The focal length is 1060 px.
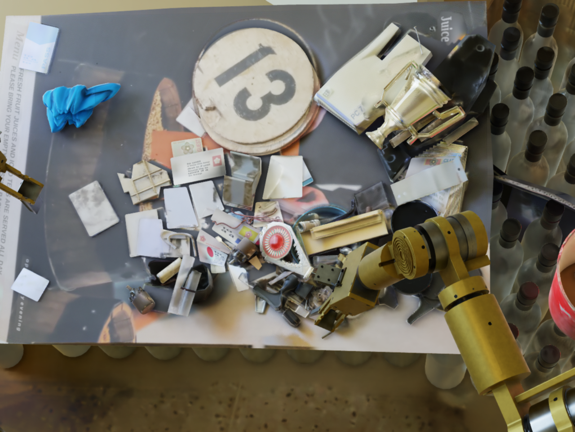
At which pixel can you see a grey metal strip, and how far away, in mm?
(422, 178), 1689 mm

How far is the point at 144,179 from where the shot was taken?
1788 millimetres

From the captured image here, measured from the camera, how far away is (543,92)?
6.436ft

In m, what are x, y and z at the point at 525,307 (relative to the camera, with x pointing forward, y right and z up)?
(1.738, 0.391, -0.150)

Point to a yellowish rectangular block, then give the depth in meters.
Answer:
[366,222], 1.687 meters

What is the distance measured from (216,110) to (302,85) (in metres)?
0.153

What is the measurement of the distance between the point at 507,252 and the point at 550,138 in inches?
9.26

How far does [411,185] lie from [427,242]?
1.354 feet

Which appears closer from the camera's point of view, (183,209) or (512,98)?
(183,209)

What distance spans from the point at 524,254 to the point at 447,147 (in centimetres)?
31.3

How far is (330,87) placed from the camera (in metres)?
1.768

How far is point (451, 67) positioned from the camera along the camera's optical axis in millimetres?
1724

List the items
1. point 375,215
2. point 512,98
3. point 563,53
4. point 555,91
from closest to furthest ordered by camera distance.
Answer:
point 375,215 < point 512,98 < point 563,53 < point 555,91

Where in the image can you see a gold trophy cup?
[418, 86]

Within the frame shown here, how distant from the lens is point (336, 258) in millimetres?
1681

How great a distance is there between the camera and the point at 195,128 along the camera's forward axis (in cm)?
180.6

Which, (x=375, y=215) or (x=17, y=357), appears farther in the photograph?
(x=17, y=357)

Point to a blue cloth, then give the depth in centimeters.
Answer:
(76, 97), 179.6 centimeters

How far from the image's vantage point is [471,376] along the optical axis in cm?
125.4

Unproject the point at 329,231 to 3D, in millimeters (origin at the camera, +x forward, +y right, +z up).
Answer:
(1694, 67, -25)

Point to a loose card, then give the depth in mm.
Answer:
[169,252], 1736 mm

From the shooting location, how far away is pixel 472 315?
1249 millimetres
